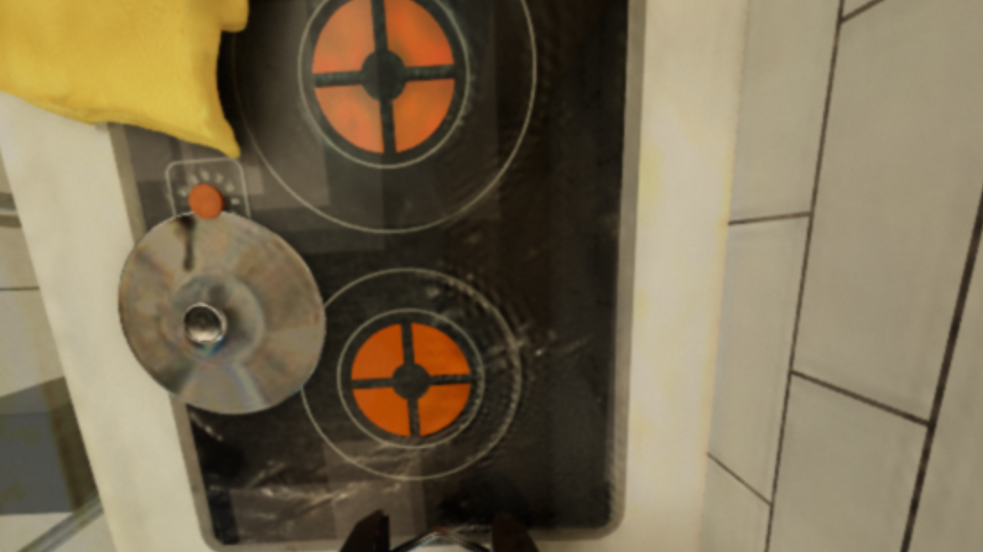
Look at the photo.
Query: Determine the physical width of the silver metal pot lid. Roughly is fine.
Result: 8 cm, roughly.
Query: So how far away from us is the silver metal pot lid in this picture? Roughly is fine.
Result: Depth: 15 cm.
